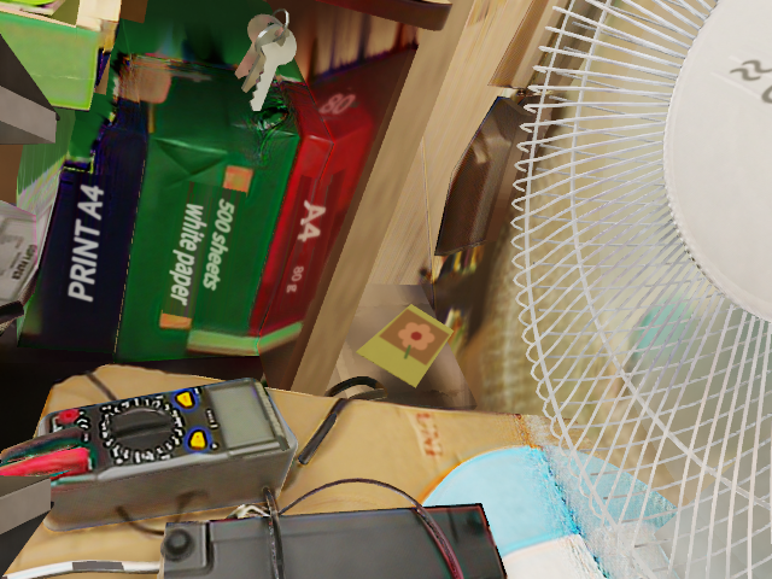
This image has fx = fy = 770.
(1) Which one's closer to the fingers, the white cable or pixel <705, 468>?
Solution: pixel <705, 468>
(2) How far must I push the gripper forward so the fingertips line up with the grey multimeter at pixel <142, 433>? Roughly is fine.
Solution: approx. 0.27 meters
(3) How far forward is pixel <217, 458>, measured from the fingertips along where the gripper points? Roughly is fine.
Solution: approx. 0.28 meters
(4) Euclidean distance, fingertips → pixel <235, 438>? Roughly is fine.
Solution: approx. 0.31 meters
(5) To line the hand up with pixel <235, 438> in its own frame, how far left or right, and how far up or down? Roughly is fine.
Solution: 0.04 meters left / 0.08 meters down
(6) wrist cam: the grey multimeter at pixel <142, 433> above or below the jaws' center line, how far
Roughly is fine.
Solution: 0.07 meters down
